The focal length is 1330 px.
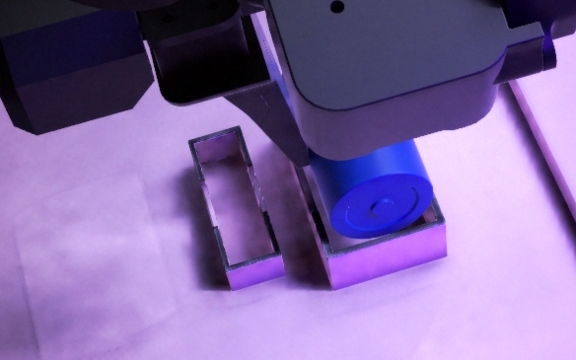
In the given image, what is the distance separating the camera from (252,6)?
0.327 m

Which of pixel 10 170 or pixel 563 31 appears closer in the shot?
pixel 563 31

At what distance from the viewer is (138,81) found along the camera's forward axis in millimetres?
338

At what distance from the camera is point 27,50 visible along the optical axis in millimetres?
329

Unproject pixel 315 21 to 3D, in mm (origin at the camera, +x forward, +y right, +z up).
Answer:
(289, 6, 34)

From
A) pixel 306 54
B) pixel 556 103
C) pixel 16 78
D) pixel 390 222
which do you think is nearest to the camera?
pixel 306 54

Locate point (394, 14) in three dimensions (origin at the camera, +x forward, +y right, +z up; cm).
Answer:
(28.9, 2.3, 3.6)

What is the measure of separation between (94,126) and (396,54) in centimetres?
21.7

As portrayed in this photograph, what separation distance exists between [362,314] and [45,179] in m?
0.126

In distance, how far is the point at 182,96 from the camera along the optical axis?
13.79 inches

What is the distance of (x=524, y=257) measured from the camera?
0.430 meters

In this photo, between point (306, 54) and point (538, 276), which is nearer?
point (306, 54)

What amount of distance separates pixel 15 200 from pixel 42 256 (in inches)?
1.05

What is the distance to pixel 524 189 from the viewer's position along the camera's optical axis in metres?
0.445

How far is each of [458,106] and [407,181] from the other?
0.334ft

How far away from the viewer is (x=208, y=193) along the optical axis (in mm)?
447

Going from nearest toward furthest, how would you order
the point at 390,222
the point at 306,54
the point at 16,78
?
1. the point at 306,54
2. the point at 16,78
3. the point at 390,222

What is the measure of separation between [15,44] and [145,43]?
6.82 inches

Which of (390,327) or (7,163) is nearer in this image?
(390,327)

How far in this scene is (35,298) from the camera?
1.458 ft

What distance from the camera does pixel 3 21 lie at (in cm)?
33.2

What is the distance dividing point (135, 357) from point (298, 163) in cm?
8.2

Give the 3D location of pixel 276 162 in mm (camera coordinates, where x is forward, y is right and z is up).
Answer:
(463, -4, 6)
